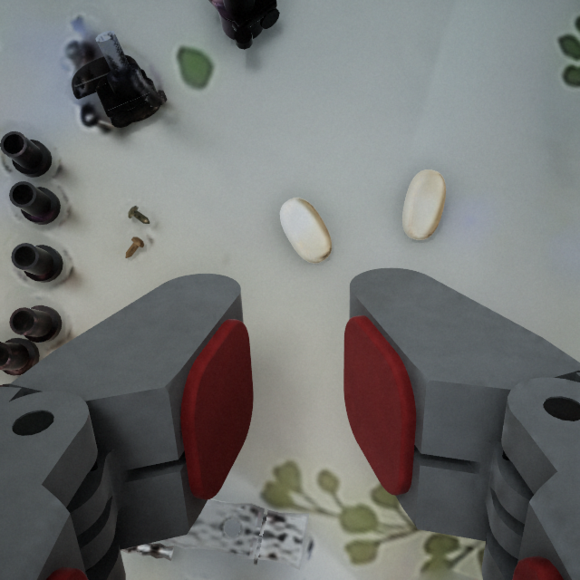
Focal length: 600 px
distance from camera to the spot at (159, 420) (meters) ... 0.103
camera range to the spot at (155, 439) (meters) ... 0.104
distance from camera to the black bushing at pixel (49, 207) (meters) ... 0.183
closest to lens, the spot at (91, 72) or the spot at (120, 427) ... spot at (120, 427)
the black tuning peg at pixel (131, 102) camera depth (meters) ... 0.181
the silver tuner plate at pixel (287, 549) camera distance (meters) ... 0.174
